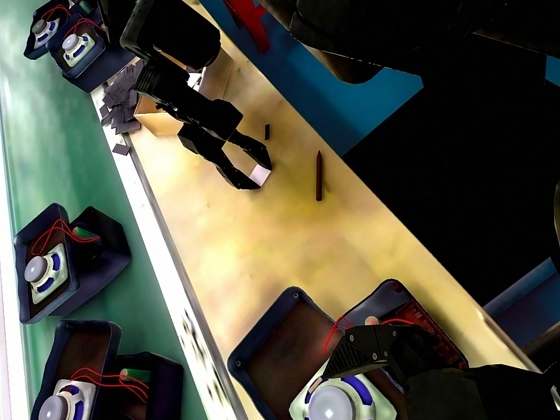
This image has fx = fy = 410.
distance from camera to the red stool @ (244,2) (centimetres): 194.4
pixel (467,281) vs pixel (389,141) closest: pixel (467,281)
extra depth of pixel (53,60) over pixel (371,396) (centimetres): 105.0
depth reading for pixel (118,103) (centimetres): 112.4
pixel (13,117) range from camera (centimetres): 148.3
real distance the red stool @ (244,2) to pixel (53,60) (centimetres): 90.4
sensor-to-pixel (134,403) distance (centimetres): 71.6
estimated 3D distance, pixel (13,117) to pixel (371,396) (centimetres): 156.7
